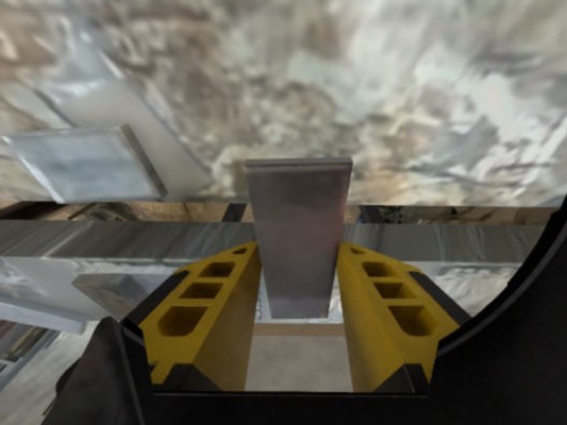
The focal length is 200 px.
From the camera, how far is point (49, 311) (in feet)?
0.612

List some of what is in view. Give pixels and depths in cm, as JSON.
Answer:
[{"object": "small gray plate", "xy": [96, 151], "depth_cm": 8.3}, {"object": "tall gray plate", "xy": [295, 238], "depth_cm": 9.1}]

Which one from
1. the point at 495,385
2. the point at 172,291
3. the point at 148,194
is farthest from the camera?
the point at 148,194

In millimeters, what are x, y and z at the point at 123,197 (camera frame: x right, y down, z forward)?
(-70, -7, 97)

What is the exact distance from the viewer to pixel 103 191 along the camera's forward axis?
0.096m

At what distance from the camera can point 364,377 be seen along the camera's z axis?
2.52 inches

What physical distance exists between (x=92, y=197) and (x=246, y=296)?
84mm

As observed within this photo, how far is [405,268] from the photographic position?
0.071m

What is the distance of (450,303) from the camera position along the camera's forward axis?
0.053 m

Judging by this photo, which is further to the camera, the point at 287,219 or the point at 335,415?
the point at 287,219

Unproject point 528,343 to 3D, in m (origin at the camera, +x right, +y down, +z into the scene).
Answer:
(0.016, 0.008, 0.011)

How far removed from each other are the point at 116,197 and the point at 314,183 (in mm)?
90

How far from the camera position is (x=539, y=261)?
0.033 ft

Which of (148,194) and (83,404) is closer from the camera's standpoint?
(83,404)

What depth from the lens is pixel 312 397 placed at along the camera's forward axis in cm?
1.3

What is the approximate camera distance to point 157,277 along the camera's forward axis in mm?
140

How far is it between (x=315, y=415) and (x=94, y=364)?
0.014 m

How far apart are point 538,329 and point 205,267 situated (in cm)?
8.3
